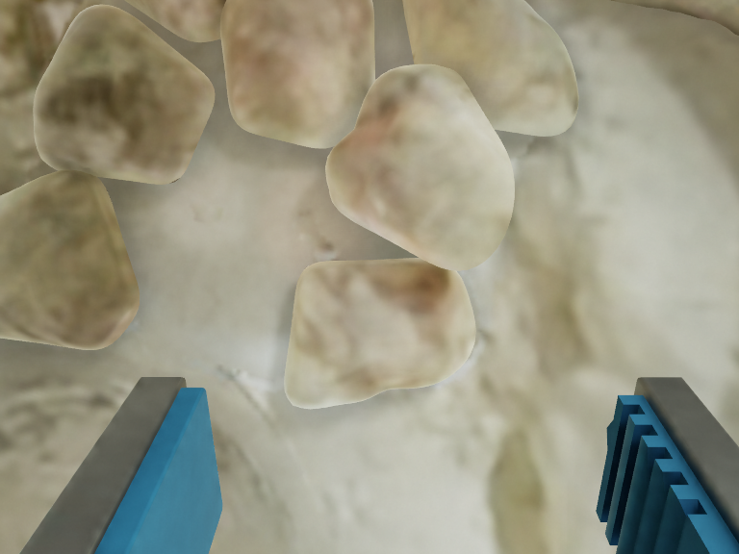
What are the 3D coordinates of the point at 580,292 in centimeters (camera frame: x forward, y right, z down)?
(17.5, 6.1, 0.5)

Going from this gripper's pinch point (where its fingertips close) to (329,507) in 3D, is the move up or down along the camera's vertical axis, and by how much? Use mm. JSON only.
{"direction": "down", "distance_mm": 43}

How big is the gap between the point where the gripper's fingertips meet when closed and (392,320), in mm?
74

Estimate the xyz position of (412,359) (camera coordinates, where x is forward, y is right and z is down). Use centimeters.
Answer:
(15.7, 1.1, 2.1)

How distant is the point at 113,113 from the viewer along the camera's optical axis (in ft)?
0.507

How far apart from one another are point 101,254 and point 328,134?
67 mm

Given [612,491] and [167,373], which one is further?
[167,373]

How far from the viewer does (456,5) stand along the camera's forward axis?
15.9 cm

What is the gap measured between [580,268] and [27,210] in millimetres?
148

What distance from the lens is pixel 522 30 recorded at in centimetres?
15.8

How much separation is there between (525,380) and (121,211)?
12.7 cm

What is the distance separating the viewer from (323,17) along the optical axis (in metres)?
0.156

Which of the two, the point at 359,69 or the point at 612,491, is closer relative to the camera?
the point at 612,491

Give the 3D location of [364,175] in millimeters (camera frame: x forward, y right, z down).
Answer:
(155, -1, -26)

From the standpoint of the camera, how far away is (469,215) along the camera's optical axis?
0.456 ft

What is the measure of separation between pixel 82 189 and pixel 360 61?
0.080 meters

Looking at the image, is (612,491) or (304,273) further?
(304,273)

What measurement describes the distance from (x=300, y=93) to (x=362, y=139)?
0.79 inches

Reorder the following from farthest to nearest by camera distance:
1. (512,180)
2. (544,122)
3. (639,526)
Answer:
1. (544,122)
2. (512,180)
3. (639,526)

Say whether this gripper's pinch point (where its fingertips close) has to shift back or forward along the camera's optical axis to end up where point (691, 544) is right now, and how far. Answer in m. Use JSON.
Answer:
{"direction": "back", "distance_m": 0.025}

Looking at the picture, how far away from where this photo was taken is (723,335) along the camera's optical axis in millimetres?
143

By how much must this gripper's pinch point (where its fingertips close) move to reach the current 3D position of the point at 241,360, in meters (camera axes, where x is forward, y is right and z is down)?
(0.094, -0.043, 0.000)

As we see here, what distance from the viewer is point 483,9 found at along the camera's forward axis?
15.8 centimetres

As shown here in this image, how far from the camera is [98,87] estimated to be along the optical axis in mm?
155

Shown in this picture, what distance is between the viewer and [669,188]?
0.159 metres

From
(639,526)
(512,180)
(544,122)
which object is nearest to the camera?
(639,526)

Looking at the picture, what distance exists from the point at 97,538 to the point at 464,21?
5.69 inches
